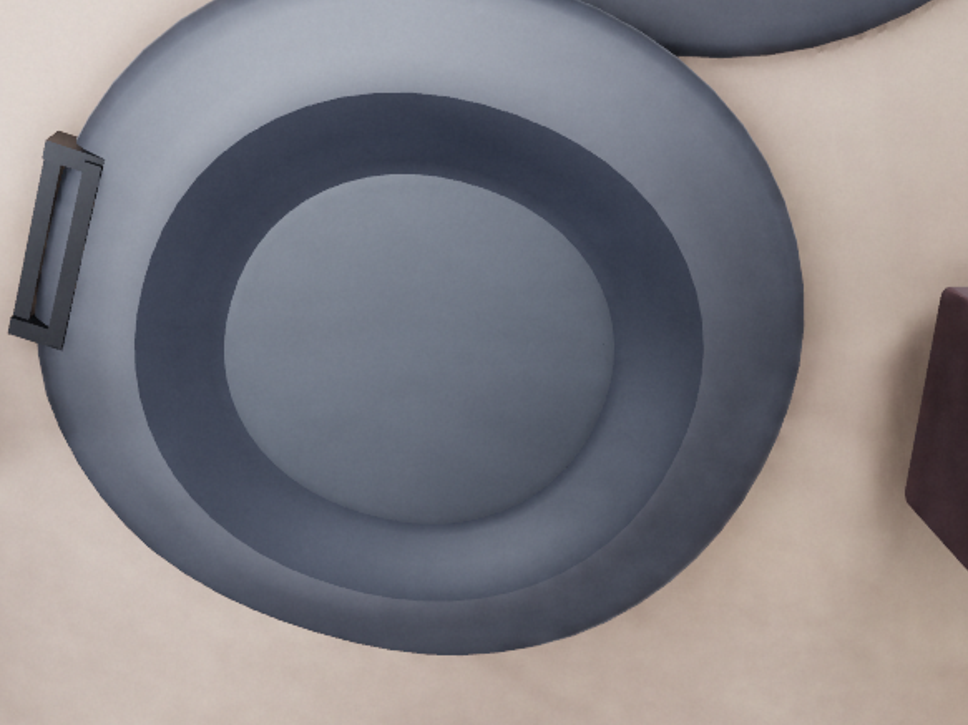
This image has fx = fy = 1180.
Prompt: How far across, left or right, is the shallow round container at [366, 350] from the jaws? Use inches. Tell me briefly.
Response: Probably 0.2 inches to the left.

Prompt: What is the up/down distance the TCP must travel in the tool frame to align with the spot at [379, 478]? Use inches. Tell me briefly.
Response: 0.4 inches down in the tool frame.

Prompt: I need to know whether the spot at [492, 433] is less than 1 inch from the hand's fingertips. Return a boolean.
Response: True

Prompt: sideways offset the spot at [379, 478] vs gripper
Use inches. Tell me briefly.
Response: About 0.2 inches to the left, I think.

